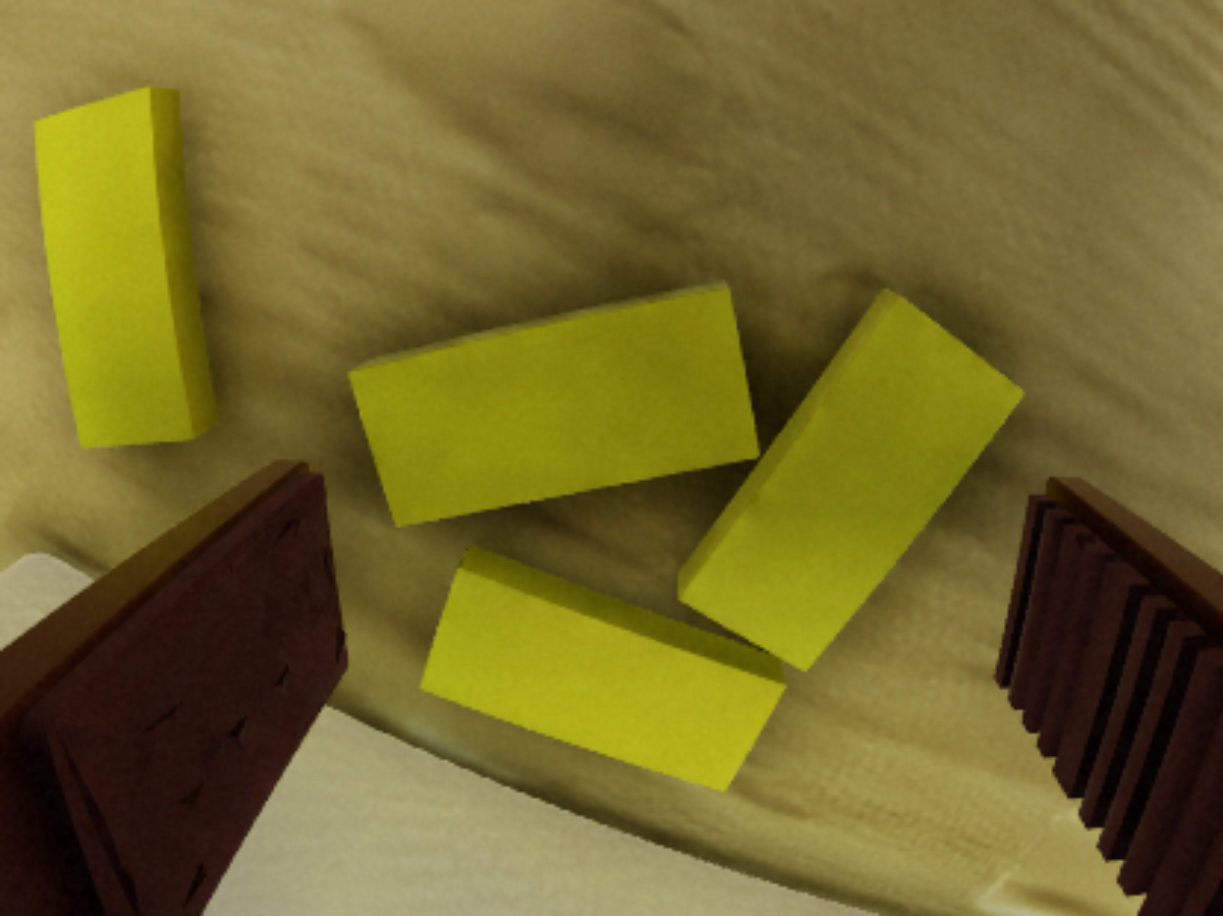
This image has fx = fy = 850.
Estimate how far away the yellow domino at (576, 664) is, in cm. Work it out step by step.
True size: about 4.5 cm
Endpoints: (442, 615), (760, 732)
Size in pixels = sqrt((760 - 442)^2 + (732 - 615)^2) = 339 px
Distance = focal length * true size / size in pixels = 850 * 4.5 / 339 = 11.3 cm
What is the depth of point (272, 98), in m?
0.089
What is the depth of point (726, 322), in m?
0.092
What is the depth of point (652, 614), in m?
0.112
